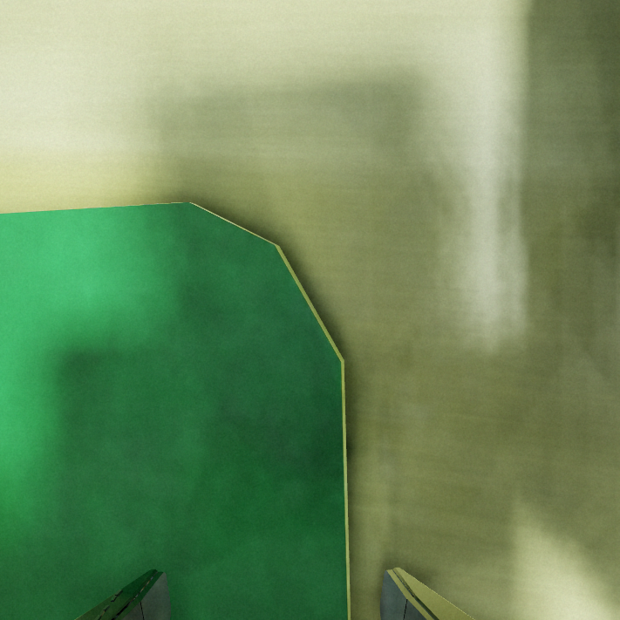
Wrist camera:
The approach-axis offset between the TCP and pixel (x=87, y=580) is 0.9 centimetres.
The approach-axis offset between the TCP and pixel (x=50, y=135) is 5.7 centimetres.
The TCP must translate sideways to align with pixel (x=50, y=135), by 4.8 centimetres left.
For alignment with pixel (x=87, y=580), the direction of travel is left.
